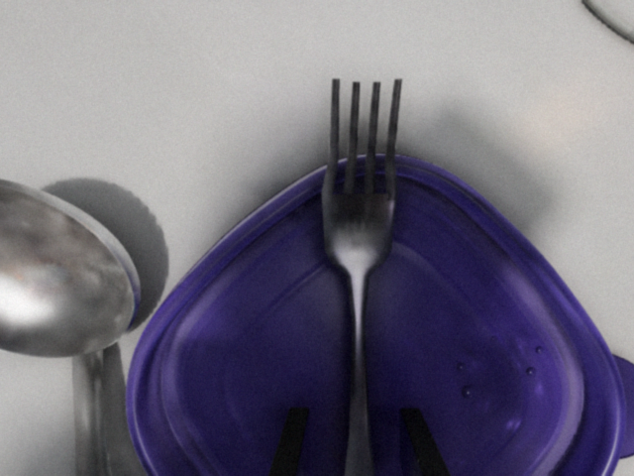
Q: Depth of the metal fork @ (367, 241) from the viewer? Roughly is fine. Answer in a sentence.
A: The metal fork @ (367, 241) lies at roughly 9 centimetres from the camera.
Q: I want to know how far the metal ladle @ (17, 239) is from the spot at (363, 349). Roughly is fine. Answer in a sentence.
A: Between the metal ladle @ (17, 239) and the spot at (363, 349), the distance is 13 centimetres.
Q: Say the depth of the metal ladle @ (17, 239). Roughly is fine. Answer in a sentence.
A: The metal ladle @ (17, 239) has a depth from the camera of 10 centimetres.
Q: Is the spot at (201, 221) nearer than 4 centimetres to the camera or not?
A: no
